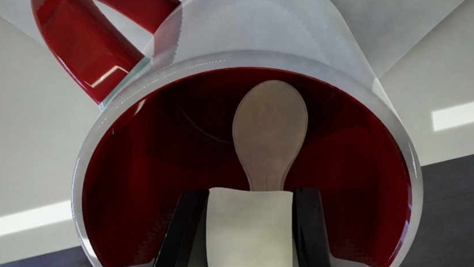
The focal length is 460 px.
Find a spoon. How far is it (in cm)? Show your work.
Pixel: (274, 122)
Endpoints: (232, 135), (304, 135)
Span in the image = 304 − 232 = 72 px
Real span ≈ 3.0 cm
Distance = focal length × real span / span in the image = 460 × 3.0 / 72 = 19.2 cm
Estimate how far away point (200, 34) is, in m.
0.12
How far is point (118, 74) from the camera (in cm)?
11.5
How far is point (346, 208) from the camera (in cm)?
16.4
